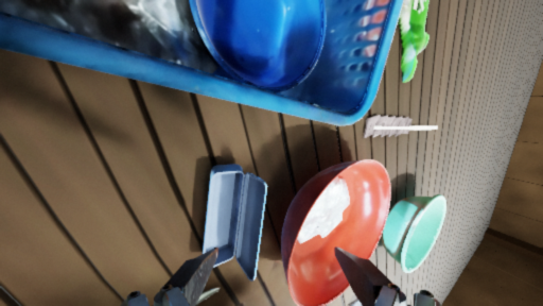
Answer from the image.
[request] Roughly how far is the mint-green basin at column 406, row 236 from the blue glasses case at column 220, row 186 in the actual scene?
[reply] around 21.4 inches
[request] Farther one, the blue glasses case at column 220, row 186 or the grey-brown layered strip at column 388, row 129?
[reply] the grey-brown layered strip
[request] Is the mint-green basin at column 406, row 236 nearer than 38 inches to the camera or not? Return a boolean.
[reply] true
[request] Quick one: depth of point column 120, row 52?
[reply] around 3.9 inches
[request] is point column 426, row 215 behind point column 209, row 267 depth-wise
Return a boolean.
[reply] true
